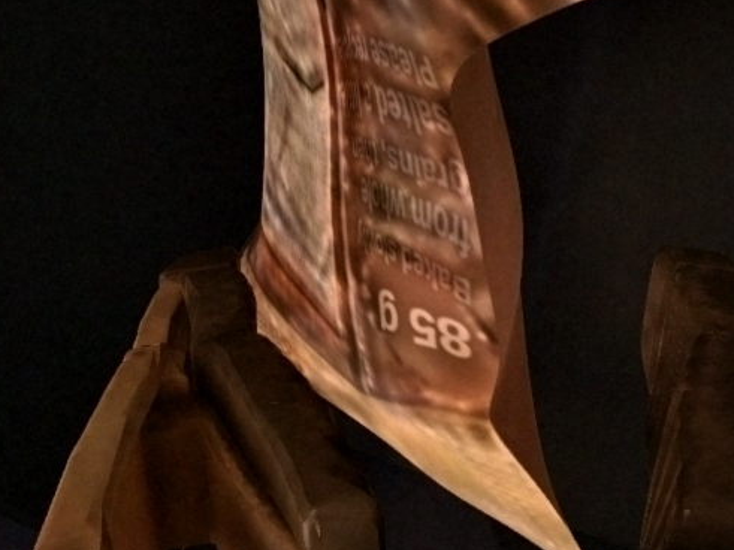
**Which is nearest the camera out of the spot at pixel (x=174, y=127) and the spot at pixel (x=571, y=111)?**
It's the spot at pixel (x=571, y=111).

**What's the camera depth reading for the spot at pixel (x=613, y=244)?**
The camera is 274 mm from the spot at pixel (x=613, y=244).

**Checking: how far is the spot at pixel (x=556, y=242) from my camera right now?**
It's about 282 mm away.

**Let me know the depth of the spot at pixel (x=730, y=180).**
I'd estimate 243 mm.

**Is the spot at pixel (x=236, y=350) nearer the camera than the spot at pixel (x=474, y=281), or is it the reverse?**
The nearer one is the spot at pixel (x=236, y=350).

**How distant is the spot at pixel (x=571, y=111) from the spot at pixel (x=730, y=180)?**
~53 mm

